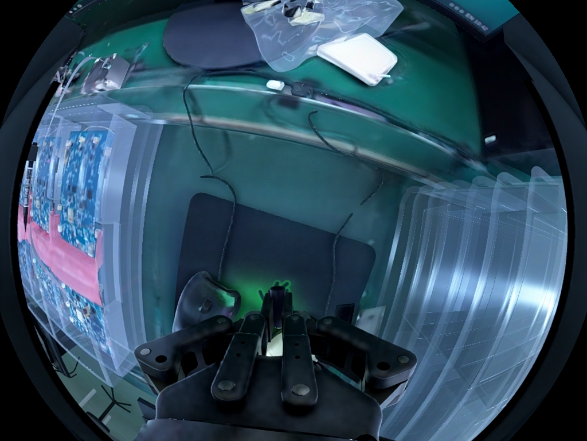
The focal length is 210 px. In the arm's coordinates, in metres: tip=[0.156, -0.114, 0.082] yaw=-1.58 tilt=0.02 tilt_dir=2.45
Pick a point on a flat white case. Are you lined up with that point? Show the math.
Flat white case: at (357, 54)
Where the gripper would land: (282, 279)
Offset right in the picture ≈ 0.080 m
Offset up in the picture ≈ 0.238 m
Picture right, in the arm's axes = (cos(yaw), sin(yaw)) = (cos(-1.58), sin(-1.58)) = (-0.009, -1.000)
Picture up, in the arm's axes = (-sin(yaw), cos(yaw)) = (1.000, -0.009)
Move = offset right * picture right + offset up * picture up = 0.080 * (-0.009, -1.000) + 0.238 * (1.000, -0.009) = (0.237, -0.082) m
New position = tip + move = (0.156, -0.114) + (0.237, -0.082) = (0.393, -0.196) m
Length of the move = sqrt(0.237^2 + (-0.082)^2) = 0.251 m
Lined up (within 0.02 m)? 0.251 >= 0.02, so no
